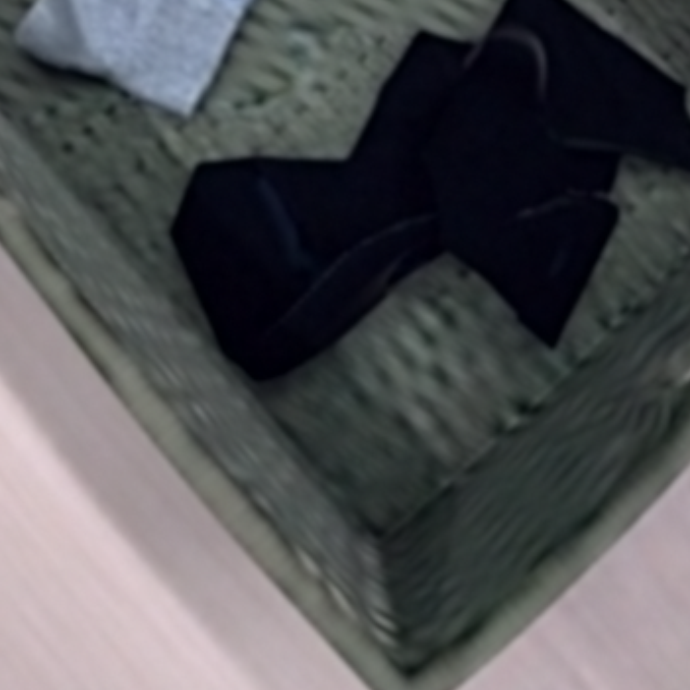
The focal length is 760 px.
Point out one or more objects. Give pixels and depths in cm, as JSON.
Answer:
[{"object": "black sock", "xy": [492, 144], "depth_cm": 23.4}, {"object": "light blue-grey sock", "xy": [150, 22], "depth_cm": 24.8}]

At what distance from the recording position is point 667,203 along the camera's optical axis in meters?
0.265

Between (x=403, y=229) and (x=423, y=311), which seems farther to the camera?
(x=423, y=311)

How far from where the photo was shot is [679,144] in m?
0.260

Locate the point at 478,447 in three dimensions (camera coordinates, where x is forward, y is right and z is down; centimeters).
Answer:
(25.9, 4.7, 3.5)

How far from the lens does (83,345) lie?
5.56 inches

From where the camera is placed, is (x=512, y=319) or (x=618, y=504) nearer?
(x=618, y=504)

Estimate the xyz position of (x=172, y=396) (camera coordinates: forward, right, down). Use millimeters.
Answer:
(162, -37, 11)

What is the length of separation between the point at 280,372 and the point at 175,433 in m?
0.103

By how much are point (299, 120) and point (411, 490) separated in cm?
13.6

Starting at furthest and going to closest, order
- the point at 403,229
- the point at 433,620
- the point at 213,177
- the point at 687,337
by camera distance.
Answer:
the point at 213,177, the point at 403,229, the point at 687,337, the point at 433,620

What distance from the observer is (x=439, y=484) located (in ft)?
0.846

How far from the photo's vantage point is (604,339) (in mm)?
260

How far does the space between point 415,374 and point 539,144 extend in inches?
3.45

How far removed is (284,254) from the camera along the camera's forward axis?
0.251 meters

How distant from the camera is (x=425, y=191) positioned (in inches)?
9.85

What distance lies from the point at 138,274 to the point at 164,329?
0.148 ft

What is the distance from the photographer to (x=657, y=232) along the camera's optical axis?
10.41 inches
